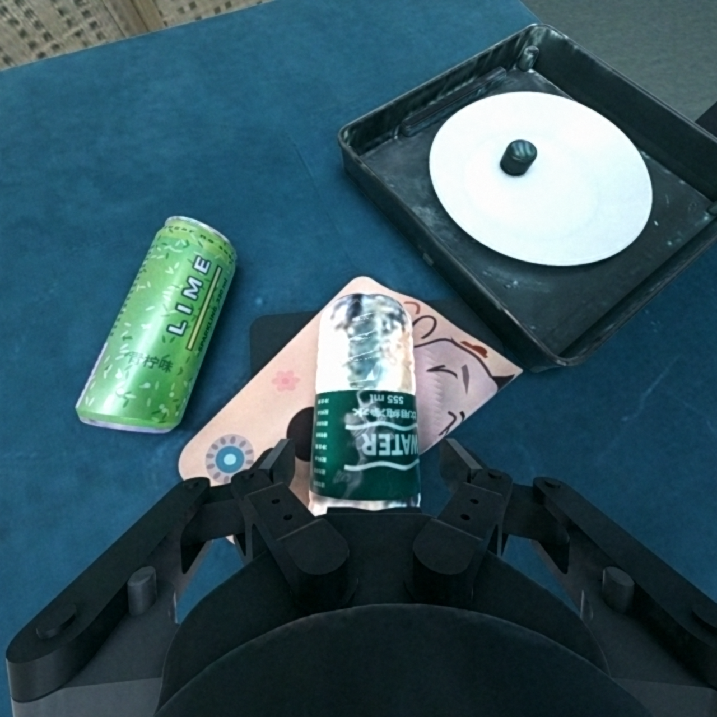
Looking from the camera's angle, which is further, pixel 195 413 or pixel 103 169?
pixel 103 169

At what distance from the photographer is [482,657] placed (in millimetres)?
25

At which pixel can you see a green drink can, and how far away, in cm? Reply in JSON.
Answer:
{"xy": [145, 334], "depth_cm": 16.4}

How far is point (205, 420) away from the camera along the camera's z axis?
0.202m

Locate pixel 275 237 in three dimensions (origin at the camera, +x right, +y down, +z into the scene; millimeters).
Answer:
(-77, -113, 247)

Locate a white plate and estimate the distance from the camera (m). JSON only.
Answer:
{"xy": [588, 164], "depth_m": 0.267}

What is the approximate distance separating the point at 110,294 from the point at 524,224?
1.243ft

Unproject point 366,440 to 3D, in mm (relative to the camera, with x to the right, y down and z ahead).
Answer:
(4, 42, 134)

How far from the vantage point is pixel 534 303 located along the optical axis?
0.748 ft

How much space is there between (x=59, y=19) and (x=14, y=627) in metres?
0.708

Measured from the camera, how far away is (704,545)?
183mm

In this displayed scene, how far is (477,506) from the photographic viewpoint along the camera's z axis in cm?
7.7

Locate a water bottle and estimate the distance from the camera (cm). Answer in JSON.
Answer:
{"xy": [369, 403], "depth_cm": 13.9}

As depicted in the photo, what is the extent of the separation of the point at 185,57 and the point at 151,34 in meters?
0.064

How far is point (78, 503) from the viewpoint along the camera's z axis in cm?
18.6

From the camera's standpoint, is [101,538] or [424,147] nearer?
[101,538]

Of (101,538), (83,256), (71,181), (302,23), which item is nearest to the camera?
(101,538)

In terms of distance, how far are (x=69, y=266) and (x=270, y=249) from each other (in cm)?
17.9

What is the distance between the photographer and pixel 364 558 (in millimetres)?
66

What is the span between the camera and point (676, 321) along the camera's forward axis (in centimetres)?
22.8
